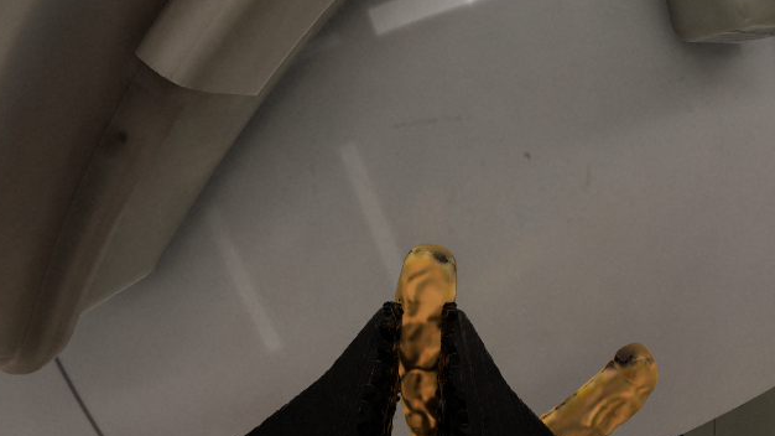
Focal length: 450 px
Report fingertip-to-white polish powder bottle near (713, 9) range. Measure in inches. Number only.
5.5
